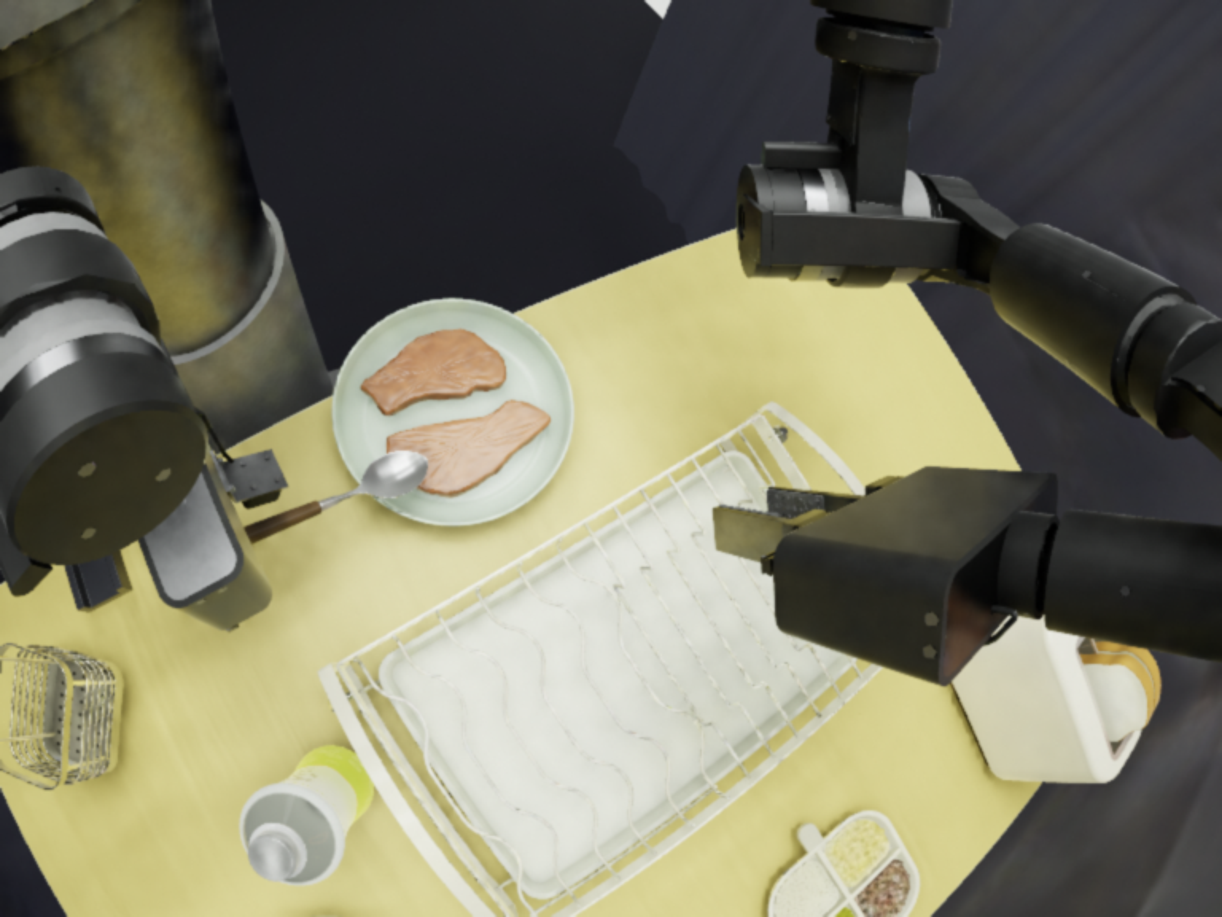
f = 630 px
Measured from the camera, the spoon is 46.5 cm away.
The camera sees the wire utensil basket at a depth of 29.0 cm.
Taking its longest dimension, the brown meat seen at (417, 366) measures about 12.7 cm.
